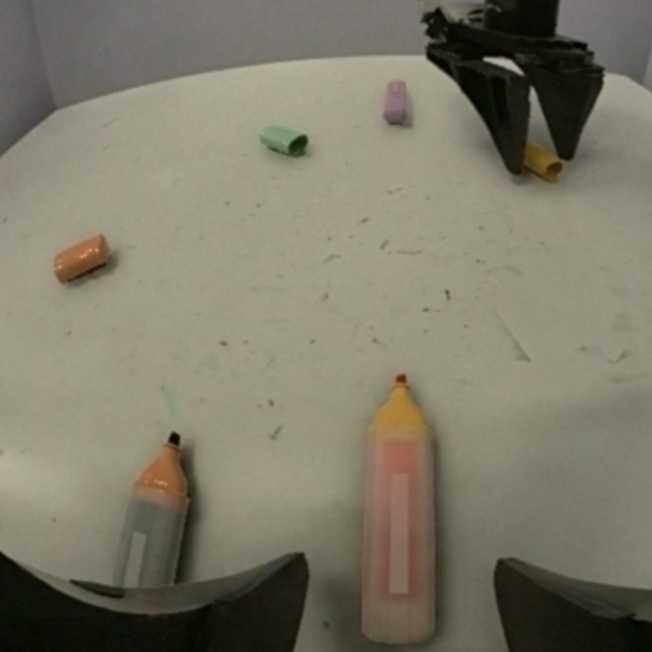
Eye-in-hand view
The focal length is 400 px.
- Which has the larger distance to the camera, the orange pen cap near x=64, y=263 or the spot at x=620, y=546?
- The orange pen cap near x=64, y=263.
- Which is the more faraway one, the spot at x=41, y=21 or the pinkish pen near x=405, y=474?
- The spot at x=41, y=21.
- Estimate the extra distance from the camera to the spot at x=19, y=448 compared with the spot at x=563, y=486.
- 1.5 inches.
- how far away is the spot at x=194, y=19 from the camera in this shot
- 19.8 inches.
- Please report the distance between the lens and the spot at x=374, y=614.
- 4.1 inches.
